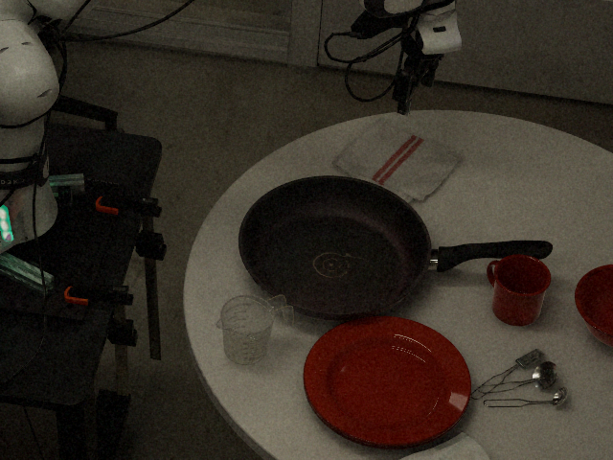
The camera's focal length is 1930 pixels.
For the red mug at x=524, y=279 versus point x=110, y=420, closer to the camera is the red mug at x=524, y=279.
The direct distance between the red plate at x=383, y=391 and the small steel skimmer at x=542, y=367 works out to 0.26 m.
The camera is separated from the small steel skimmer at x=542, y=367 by 3.02 m.
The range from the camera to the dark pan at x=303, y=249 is 3.19 m.
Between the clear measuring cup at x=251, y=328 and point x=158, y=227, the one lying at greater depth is point x=158, y=227.
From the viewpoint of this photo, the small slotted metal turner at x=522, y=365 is 3.04 m away.
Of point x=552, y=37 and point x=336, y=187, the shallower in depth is point x=336, y=187.
